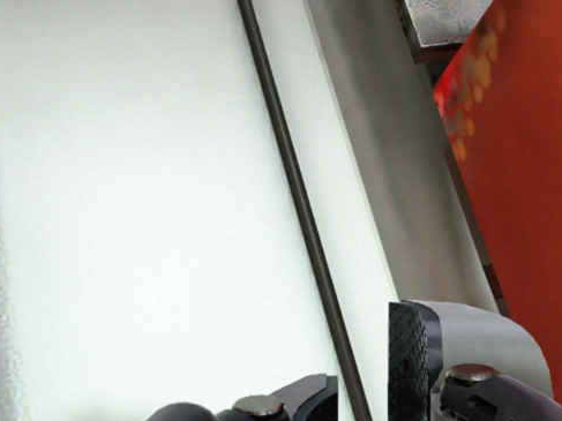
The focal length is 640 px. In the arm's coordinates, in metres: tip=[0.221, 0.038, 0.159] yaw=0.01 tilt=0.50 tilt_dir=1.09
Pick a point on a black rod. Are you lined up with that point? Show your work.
Black rod: pixel (283, 136)
Going straight down, the gripper lands at: (311, 416)
Gap right in the picture ~ -0.014 m
Gap up in the picture ~ 0.097 m
Picture right, in the arm's axes = (cos(yaw), sin(yaw)) = (cos(0.01), sin(0.01)) = (1.000, 0.010)
Picture up, in the arm's axes = (-sin(yaw), cos(yaw)) = (-0.010, 1.000)
Move = gap right * picture right + gap up * picture up = -0.014 * (1.000, 0.010) + 0.097 * (-0.010, 1.000) = (-0.015, 0.097) m
Goal = tip + move = (0.221, 0.038) + (-0.015, 0.097) = (0.206, 0.135) m
Distance to move = sqrt((-0.015)**2 + 0.097**2) = 0.098 m
Lined up (within 0.02 m)? 0.098 >= 0.02, so no
